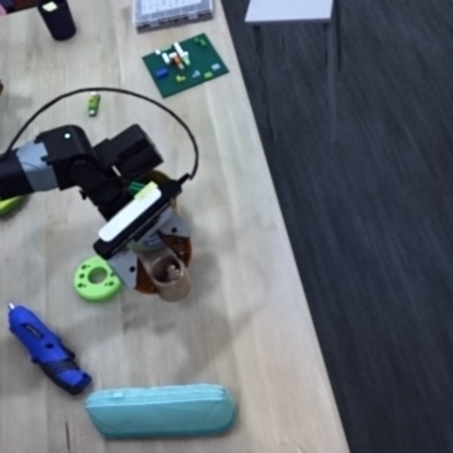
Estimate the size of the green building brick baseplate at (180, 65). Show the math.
True span ≈ 15.9 cm
Endpoints: (152, 77), (216, 51)
Apparent span = √((216 - 152)² + (77 - 51)²) = 69 px
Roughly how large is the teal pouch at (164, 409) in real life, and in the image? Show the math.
True span ≈ 21.7 cm
Endpoints: (88, 413), (234, 407)
Apparent span = √((234 - 88)² + (413 - 407)²) = 146 px
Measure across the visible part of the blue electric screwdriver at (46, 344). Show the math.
True span ≈ 5.7 cm
Endpoints: (31, 360), (56, 335)
Apparent span = √((56 - 31)² + (360 - 335)²) = 35 px
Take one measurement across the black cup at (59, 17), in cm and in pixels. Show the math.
True span ≈ 6.6 cm
Endpoints: (45, 22), (71, 13)
Apparent span = √((71 - 45)² + (22 - 13)²) = 28 px
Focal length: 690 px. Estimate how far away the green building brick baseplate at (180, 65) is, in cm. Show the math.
Depth = focal length × true span / apparent span = 690 × 15.9 / 69 = 159.0 cm
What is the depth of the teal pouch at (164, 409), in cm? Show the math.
Depth = focal length × true span / apparent span = 690 × 21.7 / 146 = 102.6 cm
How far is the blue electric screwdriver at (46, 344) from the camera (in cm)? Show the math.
Depth = focal length × true span / apparent span = 690 × 5.7 / 35 = 112.4 cm
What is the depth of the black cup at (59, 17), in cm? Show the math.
Depth = focal length × true span / apparent span = 690 × 6.6 / 28 = 162.6 cm
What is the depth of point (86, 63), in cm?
163.0
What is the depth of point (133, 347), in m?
1.157
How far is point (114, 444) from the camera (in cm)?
106.3
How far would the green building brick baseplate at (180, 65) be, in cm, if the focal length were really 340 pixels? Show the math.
Depth = focal length × true span / apparent span = 340 × 15.9 / 69 = 78.3 cm
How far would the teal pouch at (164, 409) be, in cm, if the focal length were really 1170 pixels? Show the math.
Depth = focal length × true span / apparent span = 1170 × 21.7 / 146 = 173.9 cm
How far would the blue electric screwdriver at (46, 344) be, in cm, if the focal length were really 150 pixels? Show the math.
Depth = focal length × true span / apparent span = 150 × 5.7 / 35 = 24.4 cm
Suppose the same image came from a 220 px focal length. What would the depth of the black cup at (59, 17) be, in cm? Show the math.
Depth = focal length × true span / apparent span = 220 × 6.6 / 28 = 51.9 cm
